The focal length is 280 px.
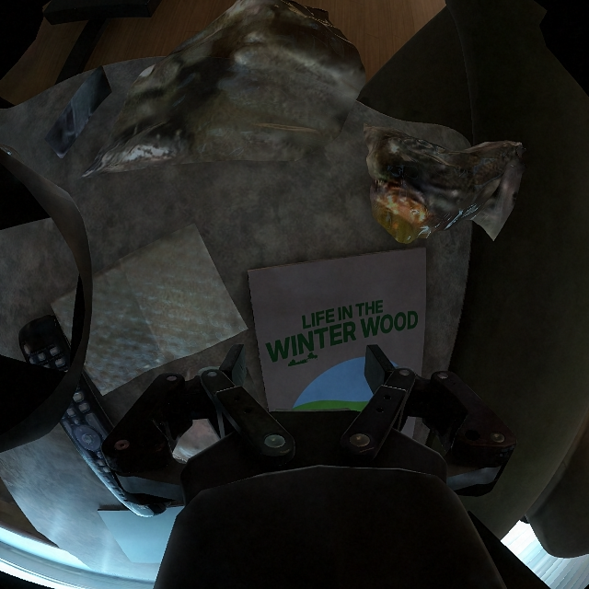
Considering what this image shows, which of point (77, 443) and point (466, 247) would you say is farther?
point (466, 247)

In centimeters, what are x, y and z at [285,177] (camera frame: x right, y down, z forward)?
(-0.6, -8.4, 19.3)

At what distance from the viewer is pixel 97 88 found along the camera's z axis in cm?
10.7

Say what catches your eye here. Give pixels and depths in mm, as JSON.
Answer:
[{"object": "flat translucent packet", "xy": [190, 300], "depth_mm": 186}, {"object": "crumpled plastic bag", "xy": [187, 108], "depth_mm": 147}, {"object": "crumpled shiny wrapper", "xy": [456, 184], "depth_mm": 179}]

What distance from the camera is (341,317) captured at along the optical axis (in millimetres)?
219

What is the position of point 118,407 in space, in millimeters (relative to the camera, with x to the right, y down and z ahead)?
(-148, 95, 194)

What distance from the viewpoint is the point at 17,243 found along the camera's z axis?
14.7 cm

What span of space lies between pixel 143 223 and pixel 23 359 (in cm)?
16.9

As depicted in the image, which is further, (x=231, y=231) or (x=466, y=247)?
(x=466, y=247)

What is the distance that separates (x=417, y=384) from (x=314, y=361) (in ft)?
0.35

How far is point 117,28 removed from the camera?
47.3cm

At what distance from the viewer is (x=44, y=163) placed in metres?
0.14

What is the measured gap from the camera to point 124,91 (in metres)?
0.15

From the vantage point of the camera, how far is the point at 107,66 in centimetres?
13.6

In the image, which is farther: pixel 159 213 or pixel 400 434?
pixel 159 213

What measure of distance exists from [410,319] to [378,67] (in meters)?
0.92

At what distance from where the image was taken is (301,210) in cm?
20.1

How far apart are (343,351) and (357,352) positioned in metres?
0.01
